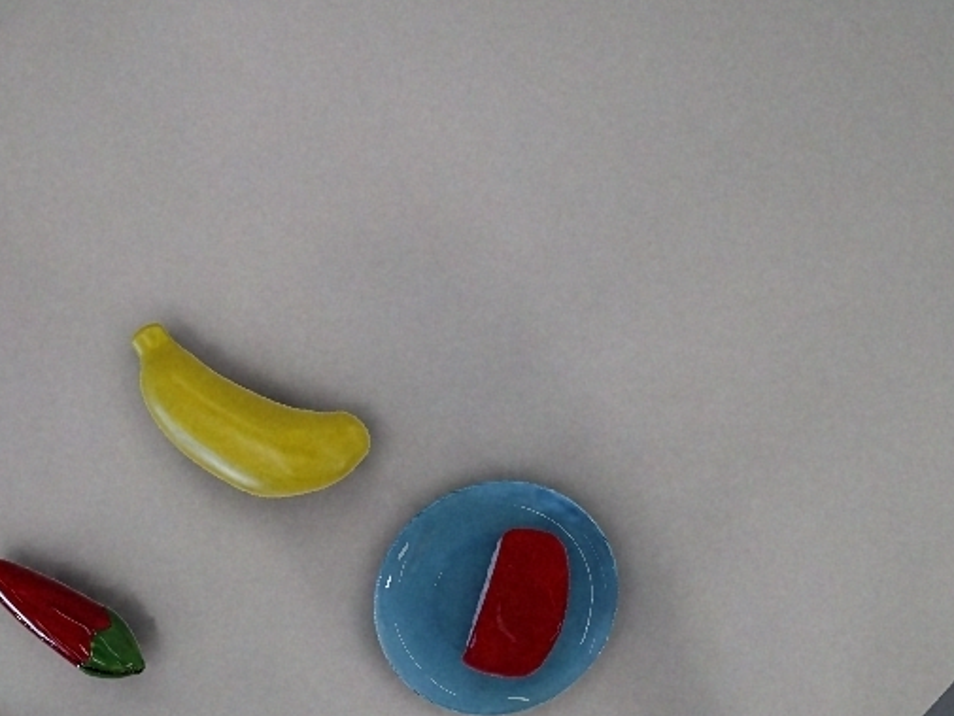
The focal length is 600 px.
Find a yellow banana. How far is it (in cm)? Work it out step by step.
Pixel: (282, 439)
Endpoints: (212, 473), (252, 391)
Span in pixels = sqrt((252 - 212)**2 + (473 - 391)**2) = 91 px
Physical span ~ 3.2 cm
Depth = focal length * physical span / span in pixels = 600 * 3.2 / 91 = 21.1 cm
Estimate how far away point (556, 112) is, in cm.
22.6
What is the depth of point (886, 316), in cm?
22.6
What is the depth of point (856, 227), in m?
0.227
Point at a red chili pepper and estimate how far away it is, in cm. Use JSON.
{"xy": [85, 624], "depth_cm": 19.7}
